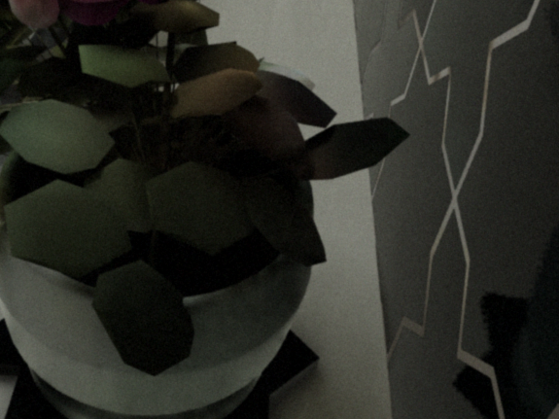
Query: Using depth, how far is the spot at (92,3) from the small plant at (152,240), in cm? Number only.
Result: 8.3
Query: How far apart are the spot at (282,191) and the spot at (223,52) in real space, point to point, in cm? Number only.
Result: 4.9
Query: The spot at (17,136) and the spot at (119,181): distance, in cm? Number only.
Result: 3.3
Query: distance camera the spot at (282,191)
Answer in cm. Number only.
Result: 24.7
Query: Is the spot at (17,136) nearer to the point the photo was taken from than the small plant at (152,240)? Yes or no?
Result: Yes
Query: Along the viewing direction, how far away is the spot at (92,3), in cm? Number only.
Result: 22.7
